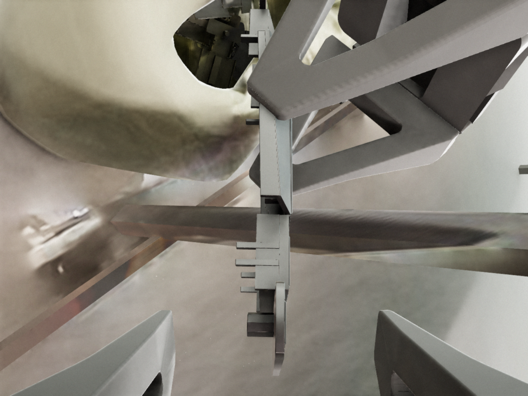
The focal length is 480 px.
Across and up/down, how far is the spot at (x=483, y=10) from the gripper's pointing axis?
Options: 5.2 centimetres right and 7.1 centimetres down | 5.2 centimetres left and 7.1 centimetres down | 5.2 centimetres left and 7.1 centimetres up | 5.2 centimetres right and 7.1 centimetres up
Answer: 5.2 centimetres right and 7.1 centimetres up
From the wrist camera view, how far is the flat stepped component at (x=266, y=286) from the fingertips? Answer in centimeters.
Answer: 1.1 centimetres
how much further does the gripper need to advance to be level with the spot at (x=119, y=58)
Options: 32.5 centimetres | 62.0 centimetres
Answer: 32.5 centimetres
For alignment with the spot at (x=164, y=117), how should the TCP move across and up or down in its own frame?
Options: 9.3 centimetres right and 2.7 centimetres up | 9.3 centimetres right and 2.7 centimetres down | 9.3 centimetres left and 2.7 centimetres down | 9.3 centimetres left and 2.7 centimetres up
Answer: 9.3 centimetres left and 2.7 centimetres down
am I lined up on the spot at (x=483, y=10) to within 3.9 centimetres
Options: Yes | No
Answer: No
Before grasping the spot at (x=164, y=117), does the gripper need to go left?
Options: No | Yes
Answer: Yes
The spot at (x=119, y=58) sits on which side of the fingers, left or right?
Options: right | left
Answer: left
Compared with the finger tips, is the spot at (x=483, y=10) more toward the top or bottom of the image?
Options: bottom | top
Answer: top
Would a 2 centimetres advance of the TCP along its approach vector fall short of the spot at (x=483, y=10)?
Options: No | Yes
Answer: Yes
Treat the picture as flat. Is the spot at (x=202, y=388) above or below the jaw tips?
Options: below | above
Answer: below
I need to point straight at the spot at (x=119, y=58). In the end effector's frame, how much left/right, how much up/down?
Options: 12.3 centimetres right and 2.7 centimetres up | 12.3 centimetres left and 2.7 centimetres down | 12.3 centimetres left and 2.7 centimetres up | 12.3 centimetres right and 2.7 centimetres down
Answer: 12.3 centimetres left and 2.7 centimetres up
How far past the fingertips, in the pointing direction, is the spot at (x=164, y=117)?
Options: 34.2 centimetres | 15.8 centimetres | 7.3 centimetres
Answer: 34.2 centimetres
